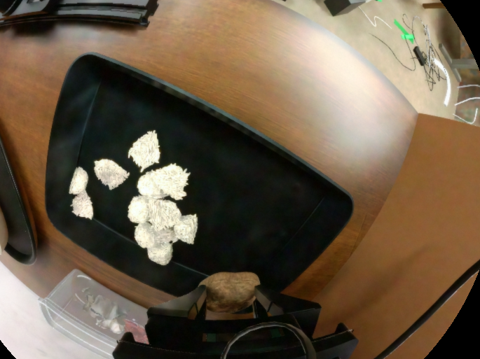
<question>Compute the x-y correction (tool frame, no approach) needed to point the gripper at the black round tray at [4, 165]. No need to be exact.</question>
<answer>Left by 0.37 m; up by 0.11 m</answer>
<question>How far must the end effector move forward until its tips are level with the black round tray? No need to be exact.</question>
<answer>0.03 m</answer>
